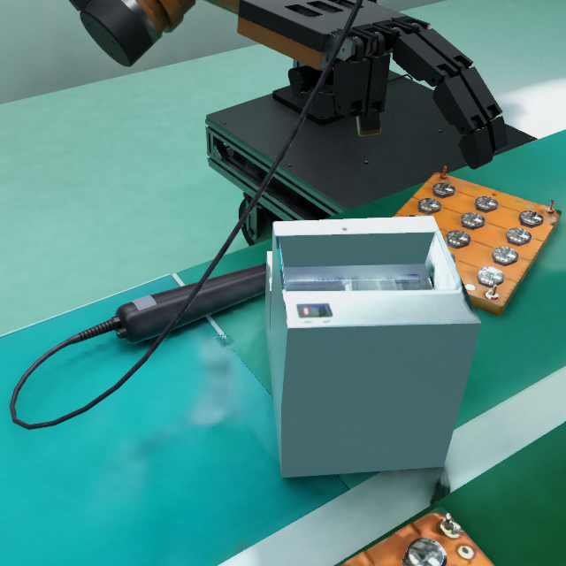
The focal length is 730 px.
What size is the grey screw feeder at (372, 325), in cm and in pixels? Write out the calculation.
Real size ~ 18.8 cm
Edge pixels: (366, 218), (381, 471)
Size in the image = sqrt((381 - 366)**2 + (471 - 218)**2) = 253 px
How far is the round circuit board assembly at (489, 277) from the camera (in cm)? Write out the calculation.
Real size ~ 2.6 cm
Edge pixels: (477, 277), (503, 277)
Size in the image = 503 - 477 = 26 px
Distance = focal length * real size / size in the image = 730 * 2.6 / 26 = 73.0 cm
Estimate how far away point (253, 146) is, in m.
1.606
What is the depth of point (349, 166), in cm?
154.4
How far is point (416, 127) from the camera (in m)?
1.682
